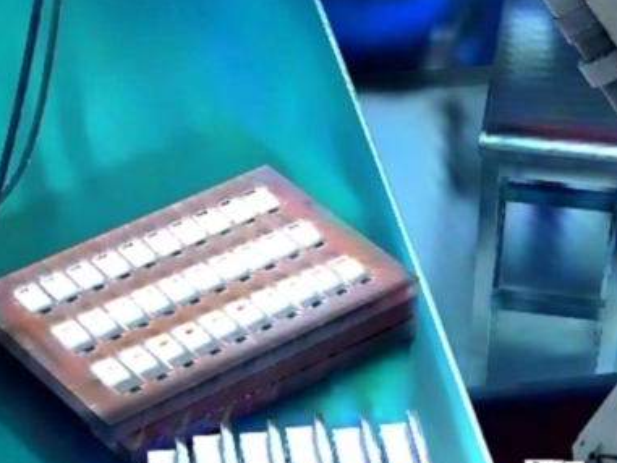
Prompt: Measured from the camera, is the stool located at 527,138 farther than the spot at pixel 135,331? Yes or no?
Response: yes

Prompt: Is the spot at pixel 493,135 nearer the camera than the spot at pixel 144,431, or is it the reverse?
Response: the spot at pixel 144,431

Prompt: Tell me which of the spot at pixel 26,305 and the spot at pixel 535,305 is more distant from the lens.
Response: the spot at pixel 535,305

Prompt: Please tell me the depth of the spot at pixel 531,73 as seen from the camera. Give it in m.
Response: about 2.80 meters

